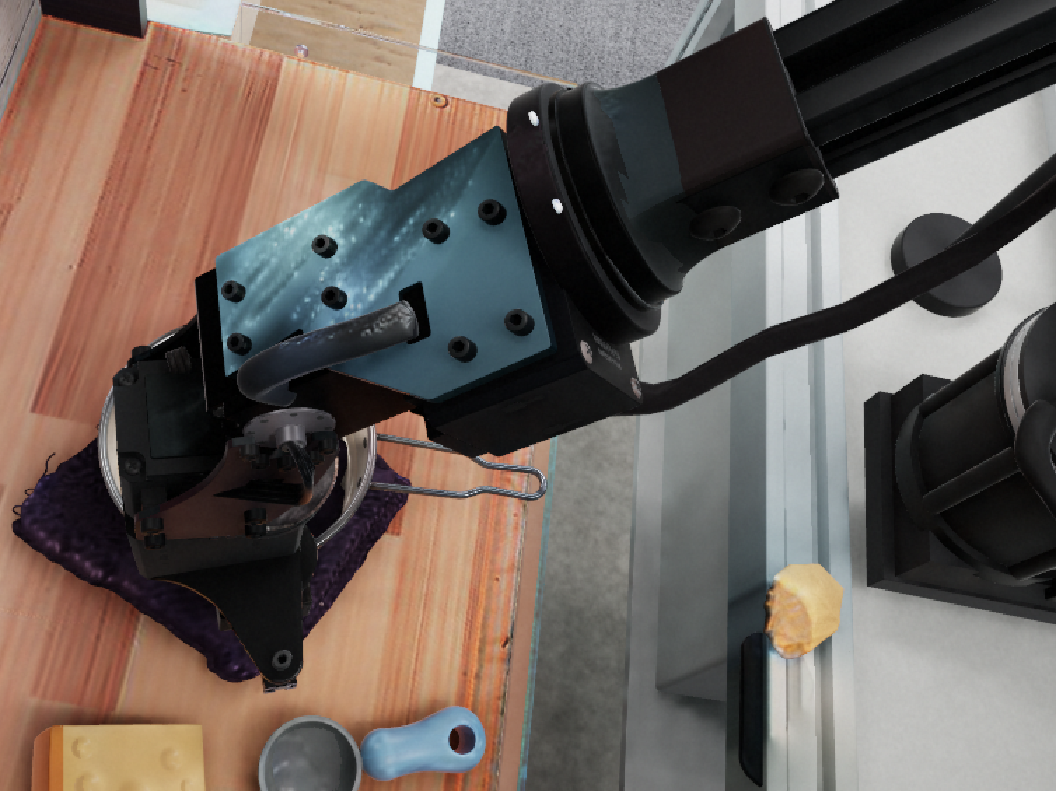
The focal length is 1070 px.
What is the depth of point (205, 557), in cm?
30.7
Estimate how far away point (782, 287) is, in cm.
51.6
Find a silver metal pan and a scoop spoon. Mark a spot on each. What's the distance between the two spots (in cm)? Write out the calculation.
Silver metal pan: at (363, 441), depth ≈ 40.2 cm
Scoop spoon: at (308, 790), depth ≈ 38.3 cm
Offset in the image plane ≈ 12.6 cm
Depth offset = 40.2 - 38.3 = 1.9 cm
Total distance = √(offset in the image plane² + depth offset²) = √(12.6² + 1.9²) = 12.7 cm
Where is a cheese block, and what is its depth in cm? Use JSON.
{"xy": [73, 765], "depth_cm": 34.6}
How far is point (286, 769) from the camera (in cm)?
38.3
